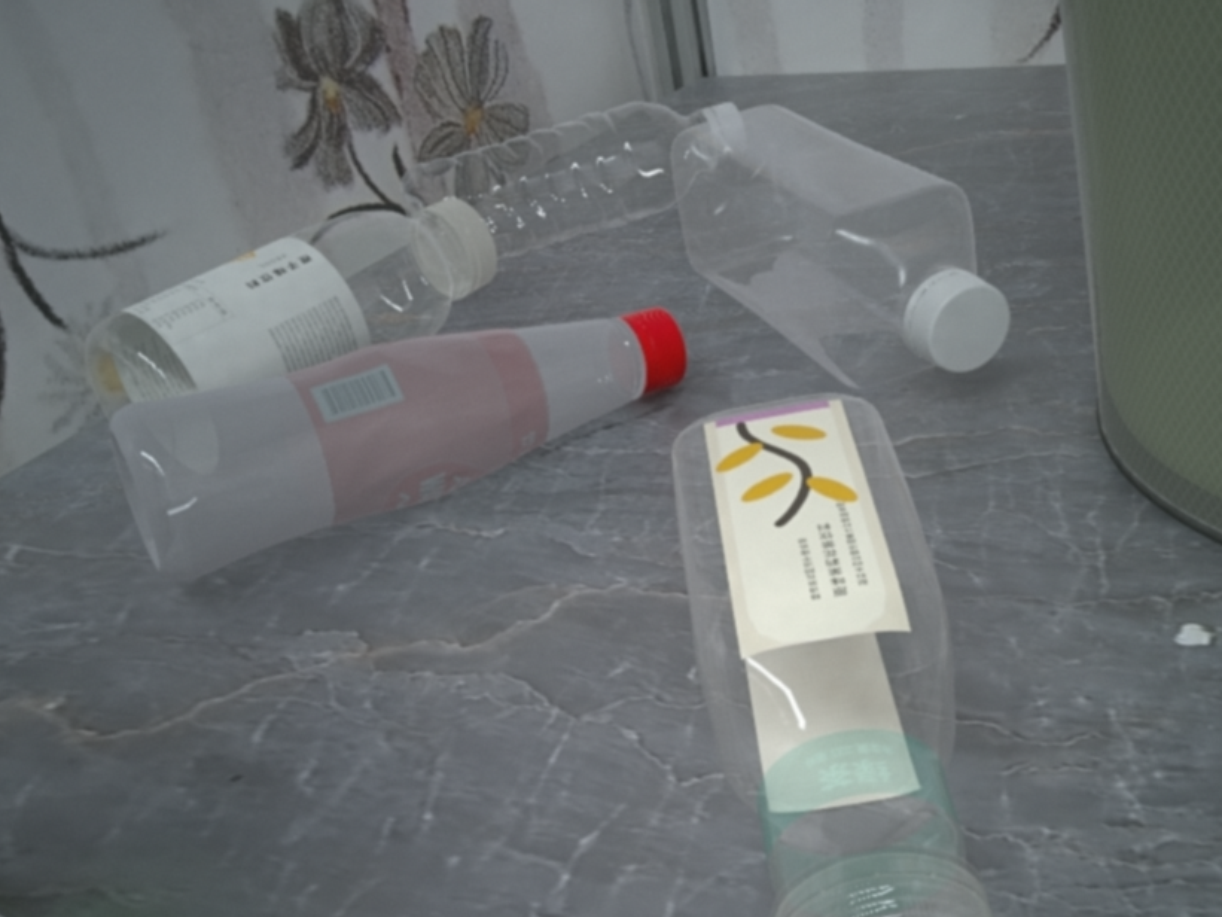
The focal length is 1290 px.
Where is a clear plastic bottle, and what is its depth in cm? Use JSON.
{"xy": [819, 237], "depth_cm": 43.0}
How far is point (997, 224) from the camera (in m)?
0.562
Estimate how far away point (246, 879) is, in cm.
31.1
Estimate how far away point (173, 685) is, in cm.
38.7
